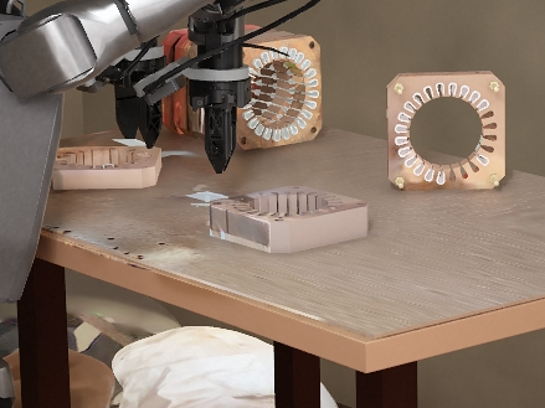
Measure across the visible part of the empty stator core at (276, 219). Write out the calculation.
Physical size ≈ 16.2 cm
Edges: (210, 219), (367, 219)
Size in the image = 367 - 210 = 157 px
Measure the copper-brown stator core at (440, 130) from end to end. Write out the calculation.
Physical size ≈ 13.0 cm
Edges: (387, 131), (505, 129)
Size in the image = √((505 - 387)² + (131 - 129)²) = 118 px
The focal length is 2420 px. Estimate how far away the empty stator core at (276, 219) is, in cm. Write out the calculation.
Depth = focal length × physical size / size in the image = 2420 × 16.2 / 157 = 249.7 cm
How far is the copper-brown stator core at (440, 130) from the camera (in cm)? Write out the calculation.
Depth = focal length × physical size / size in the image = 2420 × 13.0 / 118 = 266.6 cm
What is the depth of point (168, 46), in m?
2.993
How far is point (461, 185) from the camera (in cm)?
268.7
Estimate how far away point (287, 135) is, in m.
2.942
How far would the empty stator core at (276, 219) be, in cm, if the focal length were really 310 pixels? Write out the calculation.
Depth = focal length × physical size / size in the image = 310 × 16.2 / 157 = 32.0 cm
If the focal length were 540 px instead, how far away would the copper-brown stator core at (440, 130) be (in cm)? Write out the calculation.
Depth = focal length × physical size / size in the image = 540 × 13.0 / 118 = 59.5 cm
